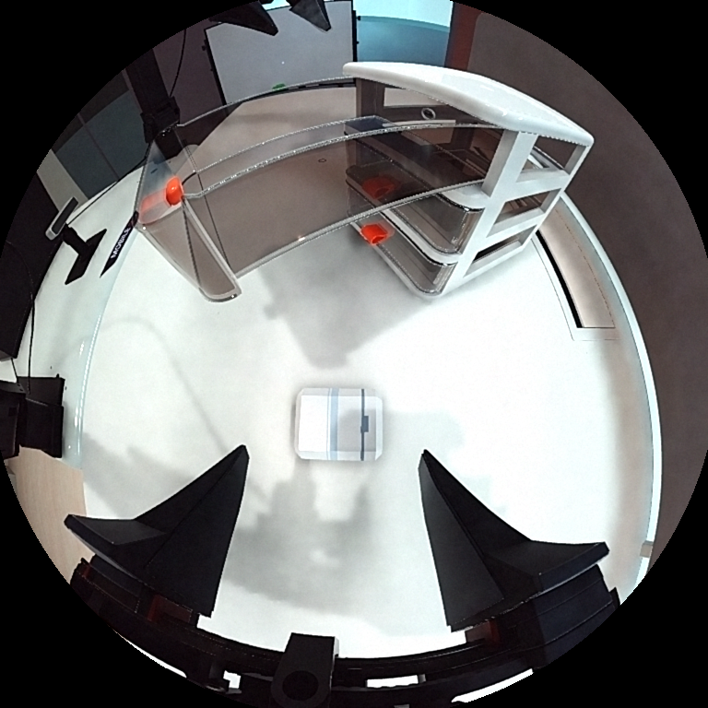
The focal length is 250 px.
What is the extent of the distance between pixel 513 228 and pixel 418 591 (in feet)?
0.943

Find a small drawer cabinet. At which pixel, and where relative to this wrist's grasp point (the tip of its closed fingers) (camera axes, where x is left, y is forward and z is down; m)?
[218,200], offset (0.026, -0.054, -0.087)

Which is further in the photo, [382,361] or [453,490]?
[382,361]

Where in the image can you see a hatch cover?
(587, 291)

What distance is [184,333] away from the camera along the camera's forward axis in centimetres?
19.3

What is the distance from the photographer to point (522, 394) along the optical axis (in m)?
0.173

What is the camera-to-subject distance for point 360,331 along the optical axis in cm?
19.1

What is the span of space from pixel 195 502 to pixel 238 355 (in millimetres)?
138

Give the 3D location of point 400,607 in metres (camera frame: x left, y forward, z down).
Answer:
(-0.035, 0.119, 0.191)

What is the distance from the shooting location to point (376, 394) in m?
0.156

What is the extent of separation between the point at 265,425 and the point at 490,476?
170mm

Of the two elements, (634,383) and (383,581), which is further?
(634,383)

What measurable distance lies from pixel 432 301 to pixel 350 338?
0.075 metres

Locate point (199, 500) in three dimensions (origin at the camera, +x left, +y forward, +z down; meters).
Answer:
(0.052, 0.064, 0.049)

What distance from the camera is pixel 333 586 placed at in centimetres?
12.7

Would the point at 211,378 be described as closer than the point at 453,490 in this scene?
No

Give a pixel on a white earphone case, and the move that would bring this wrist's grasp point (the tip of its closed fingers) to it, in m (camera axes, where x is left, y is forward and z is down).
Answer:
(321, 422), offset (0.010, 0.043, -0.007)

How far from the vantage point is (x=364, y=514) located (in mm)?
147

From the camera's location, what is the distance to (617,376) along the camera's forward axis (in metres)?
0.174

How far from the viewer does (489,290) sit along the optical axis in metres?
0.204
